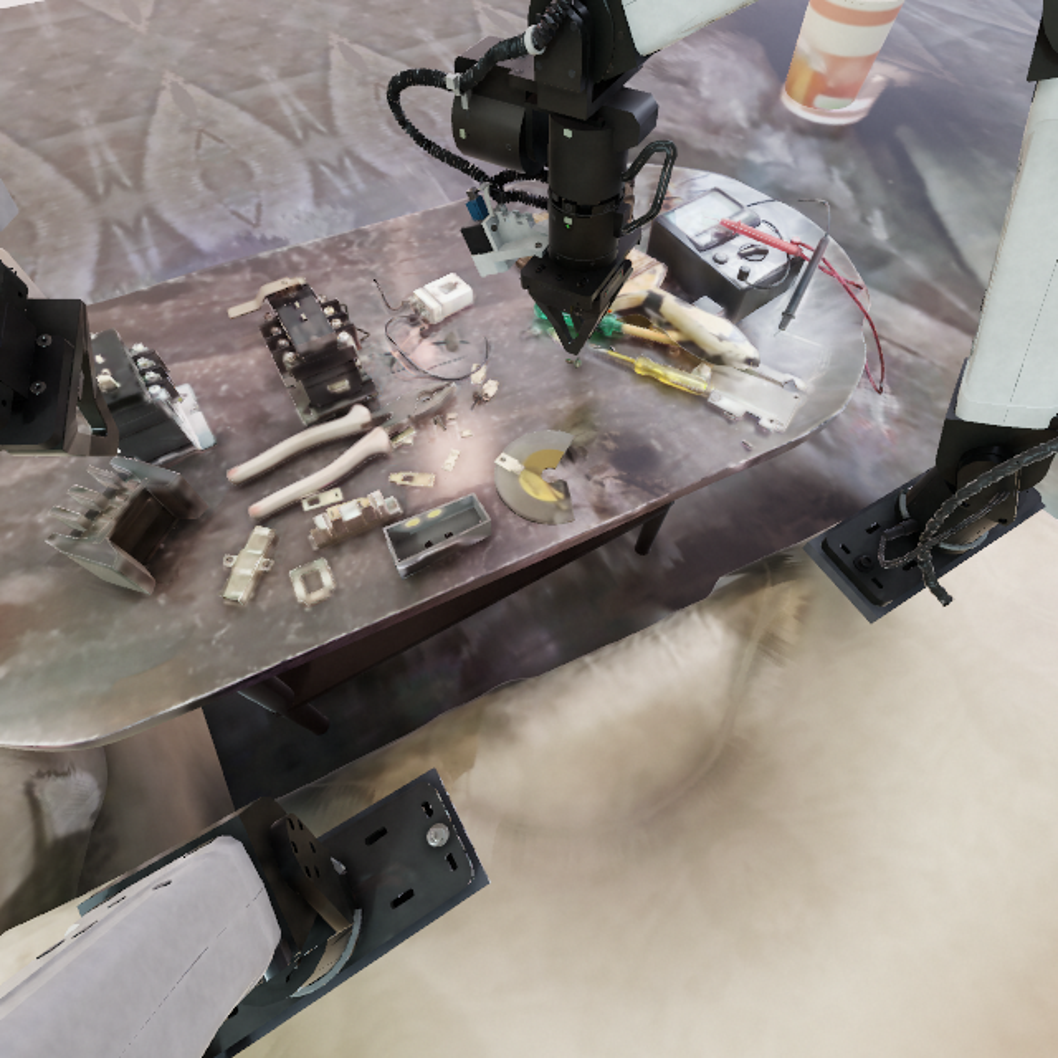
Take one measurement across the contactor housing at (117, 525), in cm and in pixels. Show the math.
Real size: about 8.9 cm
Edges: (88, 570), (156, 466)
Size in the image = sqrt((156 - 88)^2 + (570 - 466)^2) = 124 px
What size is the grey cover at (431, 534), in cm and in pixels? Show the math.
Real size: about 8.3 cm
Edges: (391, 555), (484, 509)
Size in the image = sqrt((484 - 391)^2 + (555 - 509)^2) = 104 px
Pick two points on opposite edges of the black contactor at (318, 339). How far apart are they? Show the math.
Real size: about 7.8 cm
Edges: (277, 369), (348, 319)
Size in the image = sqrt((348 - 277)^2 + (369 - 319)^2) = 87 px
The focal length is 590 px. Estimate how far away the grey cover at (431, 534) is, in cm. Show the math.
Depth = focal length * real size / size in the image = 590 * 8.3 / 104 = 47.1 cm
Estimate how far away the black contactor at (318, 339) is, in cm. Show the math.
Depth = focal length * real size / size in the image = 590 * 7.8 / 87 = 52.9 cm
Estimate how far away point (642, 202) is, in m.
0.730
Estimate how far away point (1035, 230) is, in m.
0.301
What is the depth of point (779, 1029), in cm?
43.0
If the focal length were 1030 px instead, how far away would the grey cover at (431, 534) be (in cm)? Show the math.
Depth = focal length * real size / size in the image = 1030 * 8.3 / 104 = 82.2 cm
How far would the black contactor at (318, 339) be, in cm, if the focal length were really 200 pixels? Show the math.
Depth = focal length * real size / size in the image = 200 * 7.8 / 87 = 17.9 cm
